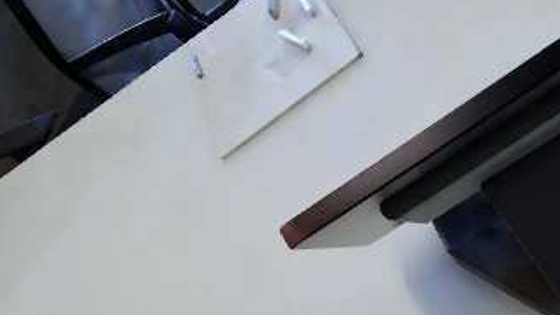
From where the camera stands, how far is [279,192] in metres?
0.708

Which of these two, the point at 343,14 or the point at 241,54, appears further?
the point at 241,54

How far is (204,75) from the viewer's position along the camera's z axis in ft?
3.095

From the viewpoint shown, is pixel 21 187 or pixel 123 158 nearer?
pixel 123 158

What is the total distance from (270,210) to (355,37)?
228mm

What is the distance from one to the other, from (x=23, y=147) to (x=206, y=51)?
0.701 meters

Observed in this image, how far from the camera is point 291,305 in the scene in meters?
0.605

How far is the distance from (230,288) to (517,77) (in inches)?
15.67

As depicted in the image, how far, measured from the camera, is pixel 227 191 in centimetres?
76.2

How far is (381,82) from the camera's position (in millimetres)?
718

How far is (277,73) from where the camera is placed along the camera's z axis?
836 millimetres

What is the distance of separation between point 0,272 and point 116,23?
758 millimetres

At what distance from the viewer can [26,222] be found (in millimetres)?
1004

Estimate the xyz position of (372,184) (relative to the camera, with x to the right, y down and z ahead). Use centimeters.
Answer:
(4.5, 1.3, 35.2)

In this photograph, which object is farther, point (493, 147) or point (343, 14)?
point (343, 14)

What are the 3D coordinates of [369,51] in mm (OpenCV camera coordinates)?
(95, -113, 764)

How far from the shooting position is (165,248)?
76.7 centimetres

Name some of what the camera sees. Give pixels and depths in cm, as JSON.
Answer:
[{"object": "white board", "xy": [242, 85], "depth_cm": 86.7}]
